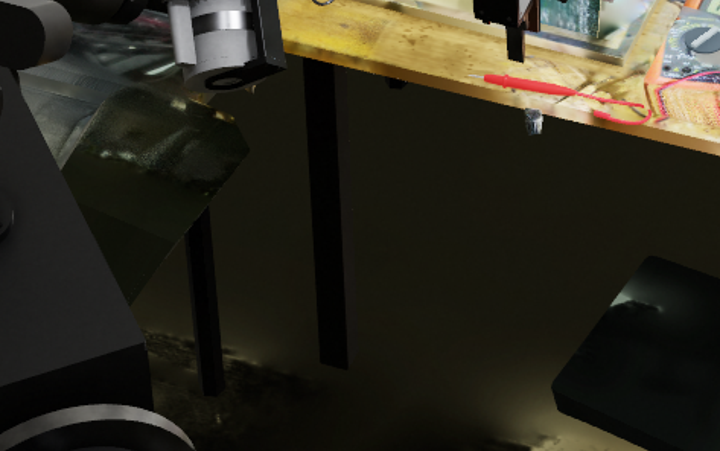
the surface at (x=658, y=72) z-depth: 2.83 metres
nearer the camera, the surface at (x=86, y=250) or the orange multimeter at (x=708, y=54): the surface at (x=86, y=250)
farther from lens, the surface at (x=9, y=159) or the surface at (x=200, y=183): the surface at (x=200, y=183)
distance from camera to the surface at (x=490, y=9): 2.70 metres
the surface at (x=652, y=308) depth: 3.02 metres
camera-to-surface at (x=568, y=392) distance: 2.93 metres
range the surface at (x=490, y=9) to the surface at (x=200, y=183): 0.40 metres
